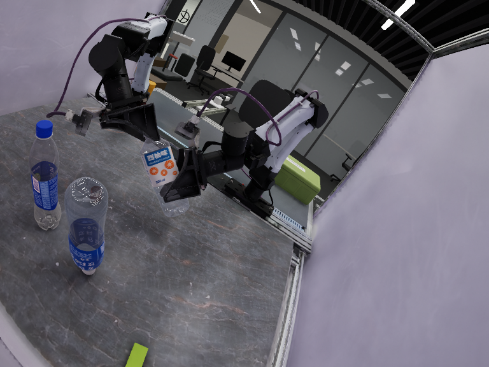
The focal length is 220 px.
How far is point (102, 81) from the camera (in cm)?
30.7
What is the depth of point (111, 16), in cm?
62.5
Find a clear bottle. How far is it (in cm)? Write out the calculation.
Position in the image: (166, 167)
Edges: (149, 179), (178, 169)
Size in pixels = √((178 − 149)² + (179 − 169)²) = 31 px
Physical size ≈ 6.4 cm
Depth = focal length × physical size ÷ size in pixels = 220 × 6.4 ÷ 31 = 45.4 cm
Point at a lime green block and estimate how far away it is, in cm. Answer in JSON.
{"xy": [135, 360], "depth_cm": 23.6}
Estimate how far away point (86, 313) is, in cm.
26.0
